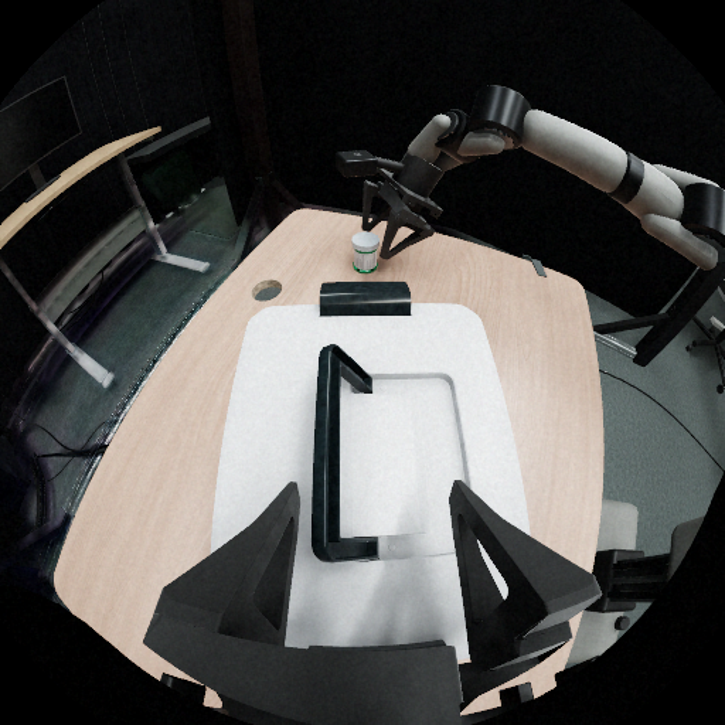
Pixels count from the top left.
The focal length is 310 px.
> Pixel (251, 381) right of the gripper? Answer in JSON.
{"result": false}
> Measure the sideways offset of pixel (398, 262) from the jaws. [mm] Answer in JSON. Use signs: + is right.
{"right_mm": 53}
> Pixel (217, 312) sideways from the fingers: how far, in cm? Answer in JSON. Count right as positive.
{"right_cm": -22.1}
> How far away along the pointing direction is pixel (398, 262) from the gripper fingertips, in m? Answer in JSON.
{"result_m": 0.410}
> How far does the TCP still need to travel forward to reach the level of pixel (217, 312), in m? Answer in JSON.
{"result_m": 0.319}
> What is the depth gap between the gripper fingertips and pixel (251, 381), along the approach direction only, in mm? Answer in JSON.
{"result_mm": 74}
